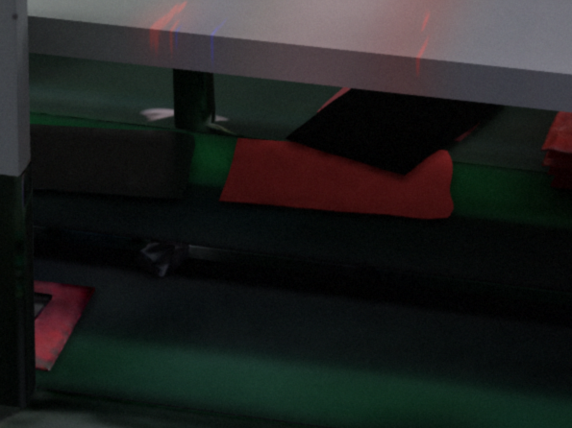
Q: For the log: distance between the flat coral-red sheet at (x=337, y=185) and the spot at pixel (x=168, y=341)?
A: 0.41 m
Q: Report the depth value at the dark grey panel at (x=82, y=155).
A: 4.52 m
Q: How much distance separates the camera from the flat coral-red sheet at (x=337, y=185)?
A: 4.44 m
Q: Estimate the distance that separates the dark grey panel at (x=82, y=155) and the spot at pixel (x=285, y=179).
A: 0.27 m
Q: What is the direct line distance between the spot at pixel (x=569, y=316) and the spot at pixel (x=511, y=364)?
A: 0.14 m
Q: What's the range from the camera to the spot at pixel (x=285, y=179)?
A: 4.46 m
